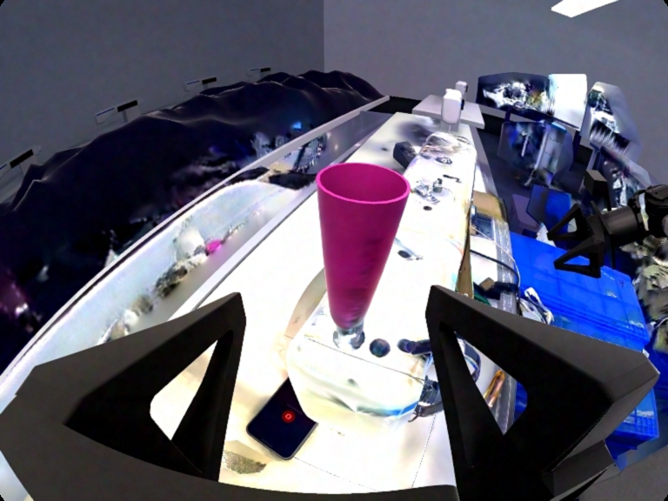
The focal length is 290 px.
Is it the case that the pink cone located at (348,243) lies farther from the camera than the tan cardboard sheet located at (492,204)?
Nope

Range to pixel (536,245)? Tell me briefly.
Pixel (536,245) sits about 999 millimeters away.

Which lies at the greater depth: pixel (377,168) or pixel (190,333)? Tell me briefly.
Pixel (377,168) is further.

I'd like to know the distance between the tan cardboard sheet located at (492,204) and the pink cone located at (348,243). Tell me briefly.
approx 838 millimeters

